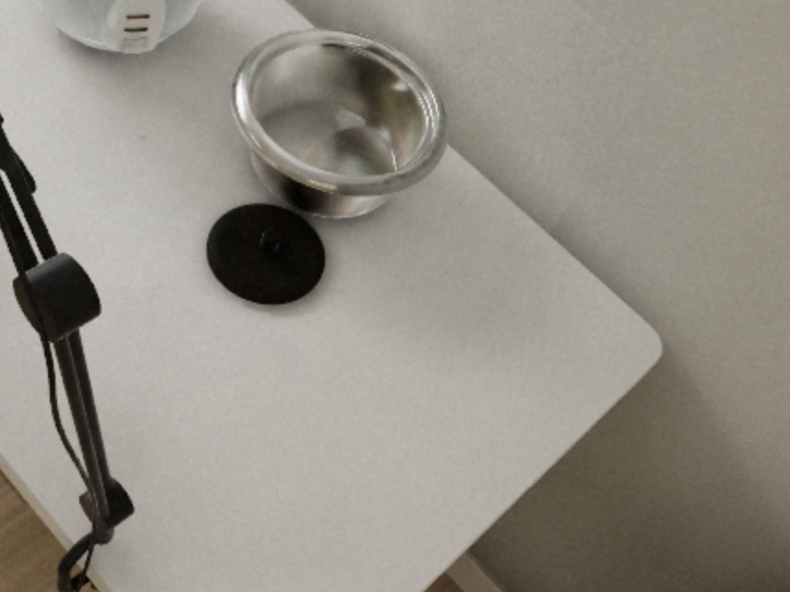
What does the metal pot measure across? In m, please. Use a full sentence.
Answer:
The real width of the metal pot is about 0.21 m.
